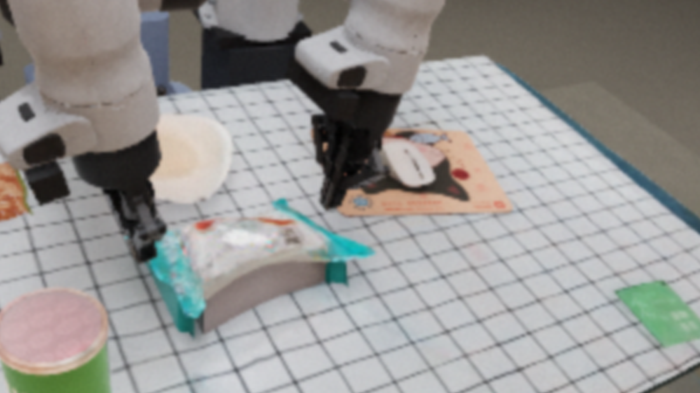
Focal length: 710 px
The green flat packet at x=666, y=321 lies at roughly 0.869 m from the camera.
The surface at x=141, y=207 lies at roughly 0.645 m from the camera.
Straight-line distance, the green flat packet at x=666, y=321 to the surface at x=136, y=160: 0.656 m.
Comparing the surface at x=478, y=181 and the surface at x=378, y=146, the smaller distance from the camera belongs to the surface at x=378, y=146.
The estimated depth of the surface at x=136, y=160 from the camera is 0.617 m.
Taking the surface at x=258, y=284 as the reference, the surface at x=239, y=54 is farther away by 0.472 m.
